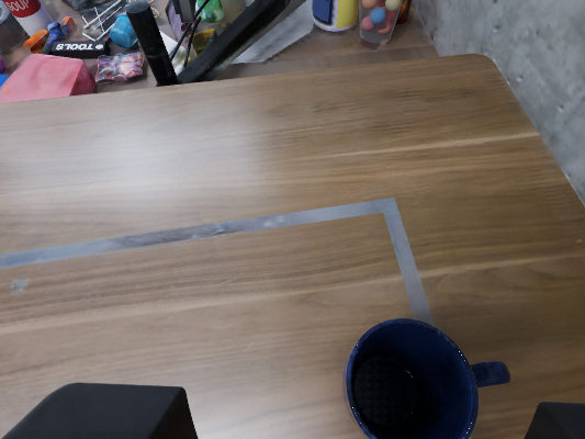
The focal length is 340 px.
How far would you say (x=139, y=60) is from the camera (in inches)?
28.05

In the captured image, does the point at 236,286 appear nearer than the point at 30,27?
Yes

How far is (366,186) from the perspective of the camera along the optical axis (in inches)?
16.28

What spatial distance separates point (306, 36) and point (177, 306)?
0.658 metres

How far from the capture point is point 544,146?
16.80 inches

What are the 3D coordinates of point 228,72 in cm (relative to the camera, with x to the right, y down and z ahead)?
(-13.2, -30.6, 70.8)

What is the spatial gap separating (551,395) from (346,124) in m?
0.373

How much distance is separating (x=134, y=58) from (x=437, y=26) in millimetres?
640

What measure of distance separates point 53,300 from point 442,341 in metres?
0.384

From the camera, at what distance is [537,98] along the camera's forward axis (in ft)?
1.463

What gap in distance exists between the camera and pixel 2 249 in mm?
401

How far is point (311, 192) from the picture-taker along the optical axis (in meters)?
0.414

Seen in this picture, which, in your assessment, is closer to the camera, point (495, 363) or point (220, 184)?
point (495, 363)

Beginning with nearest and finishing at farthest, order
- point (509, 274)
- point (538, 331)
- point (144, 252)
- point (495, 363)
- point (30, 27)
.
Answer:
point (495, 363) → point (538, 331) → point (509, 274) → point (144, 252) → point (30, 27)

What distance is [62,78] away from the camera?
65.0 cm

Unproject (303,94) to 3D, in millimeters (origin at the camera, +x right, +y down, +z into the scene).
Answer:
(17, -184, 497)

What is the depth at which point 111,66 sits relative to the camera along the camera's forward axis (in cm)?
69.5
